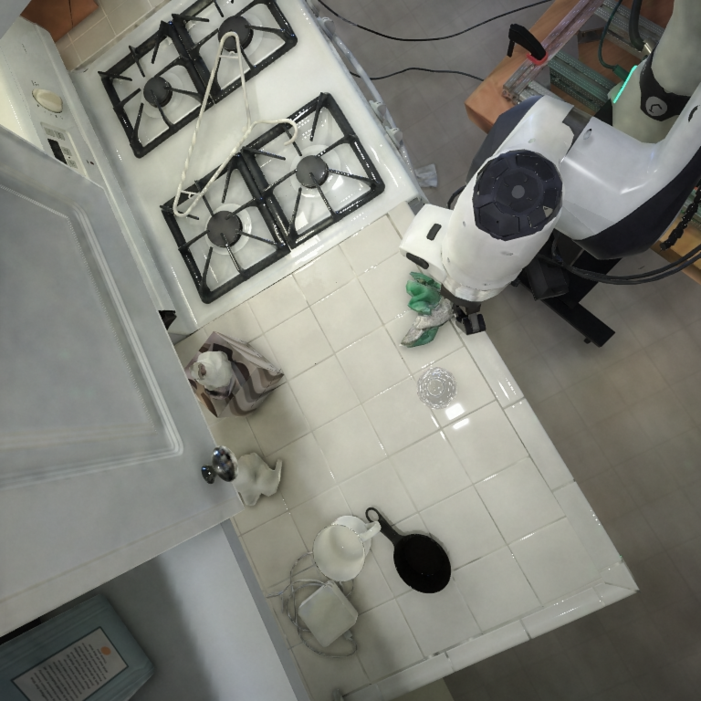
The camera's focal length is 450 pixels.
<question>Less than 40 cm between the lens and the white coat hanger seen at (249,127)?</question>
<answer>No</answer>
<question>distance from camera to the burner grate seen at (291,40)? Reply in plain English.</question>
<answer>97.4 cm.</answer>
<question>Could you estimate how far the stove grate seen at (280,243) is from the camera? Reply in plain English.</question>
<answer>It's roughly 93.5 cm from the lens.</answer>
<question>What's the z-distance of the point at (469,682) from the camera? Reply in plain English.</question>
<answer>Its depth is about 158.8 cm.</answer>
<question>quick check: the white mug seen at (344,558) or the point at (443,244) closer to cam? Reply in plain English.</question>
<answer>It looks like the point at (443,244) is nearer.</answer>
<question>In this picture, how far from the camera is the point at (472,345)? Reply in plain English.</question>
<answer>About 82.4 cm.</answer>
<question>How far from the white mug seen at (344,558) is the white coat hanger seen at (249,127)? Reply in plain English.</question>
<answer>Roughly 88.0 cm.</answer>
